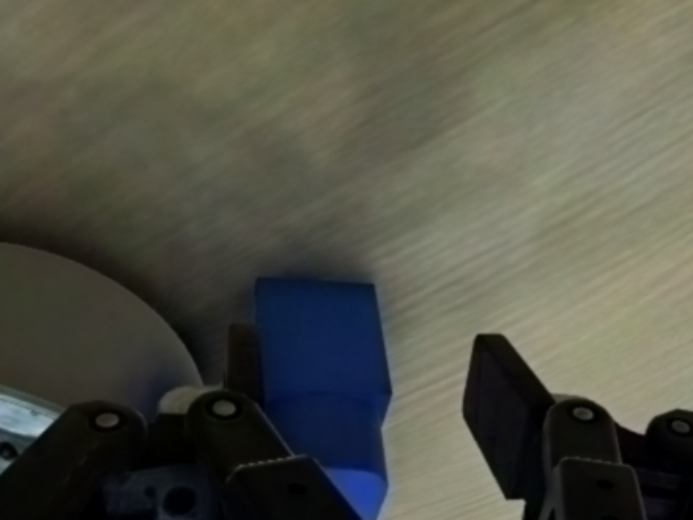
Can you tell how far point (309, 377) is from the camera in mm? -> 165 mm
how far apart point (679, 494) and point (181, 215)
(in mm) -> 126 mm
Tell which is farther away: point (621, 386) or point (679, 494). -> point (621, 386)
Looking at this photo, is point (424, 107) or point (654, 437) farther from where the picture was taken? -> point (424, 107)
